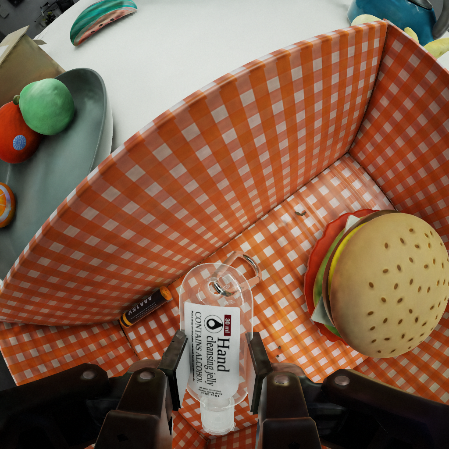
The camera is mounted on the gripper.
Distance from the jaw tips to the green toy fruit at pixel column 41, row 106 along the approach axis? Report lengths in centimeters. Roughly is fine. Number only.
3
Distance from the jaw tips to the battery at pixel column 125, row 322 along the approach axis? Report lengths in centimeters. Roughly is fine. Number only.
4
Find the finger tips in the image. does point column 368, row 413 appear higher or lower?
lower
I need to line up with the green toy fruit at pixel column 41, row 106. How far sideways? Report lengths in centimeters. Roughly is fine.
17 left
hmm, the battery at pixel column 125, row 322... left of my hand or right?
left
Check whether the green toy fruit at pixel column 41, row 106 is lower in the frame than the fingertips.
no
